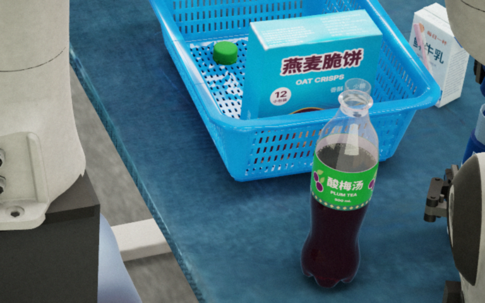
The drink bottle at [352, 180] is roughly 0.06 m across.
